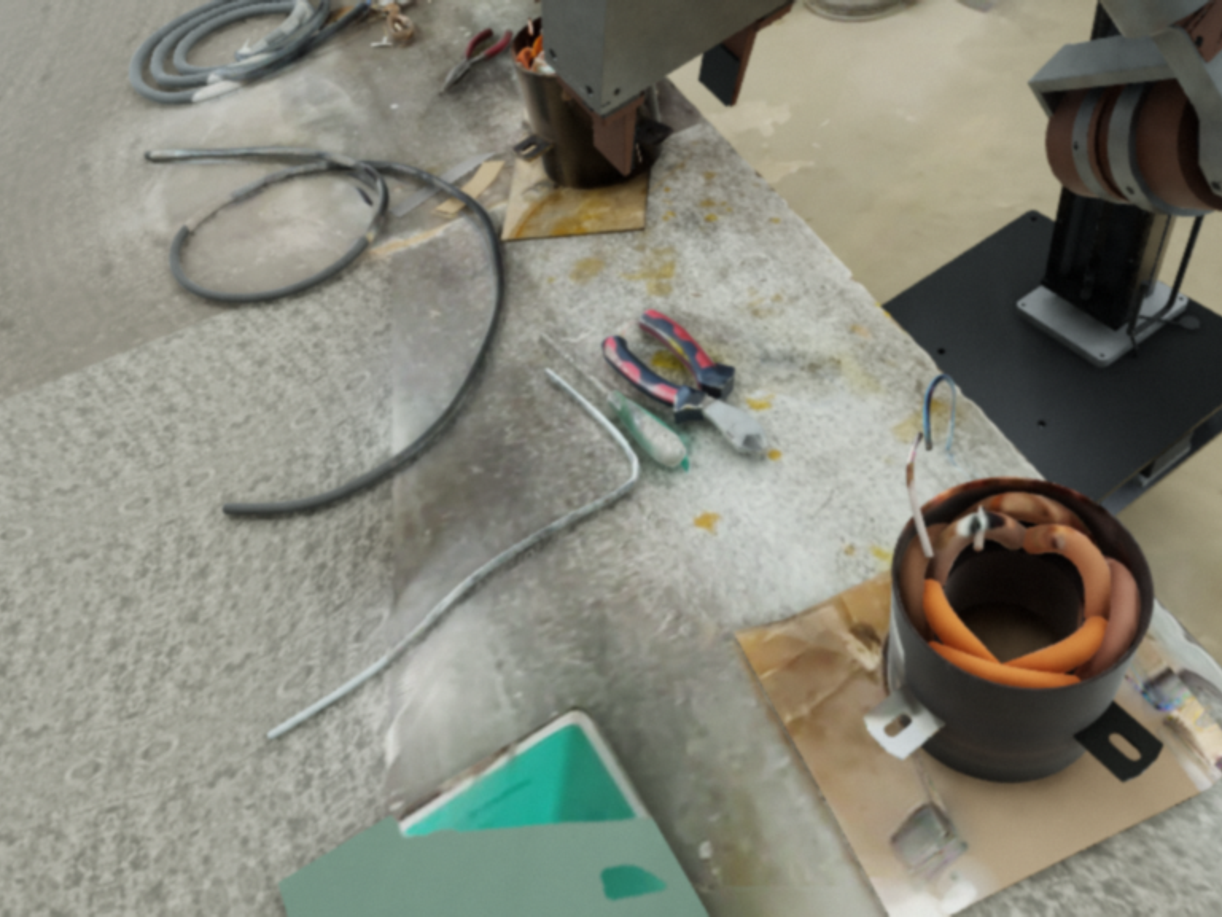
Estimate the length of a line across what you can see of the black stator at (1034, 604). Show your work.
True size ≈ 16.2 cm
Endpoints: (1005, 783), (1054, 482)
Size in the image = √((1054 − 1005)² + (783 − 482)²) = 305 px
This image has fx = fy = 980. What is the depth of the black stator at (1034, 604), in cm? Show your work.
Depth = focal length × true size ÷ size in the image = 980 × 16.2 ÷ 305 = 52.1 cm
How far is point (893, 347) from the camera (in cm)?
74.7
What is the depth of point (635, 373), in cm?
74.4
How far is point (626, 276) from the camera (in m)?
0.84
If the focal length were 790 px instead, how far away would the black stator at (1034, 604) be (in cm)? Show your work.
Depth = focal length × true size ÷ size in the image = 790 × 16.2 ÷ 305 = 42.0 cm
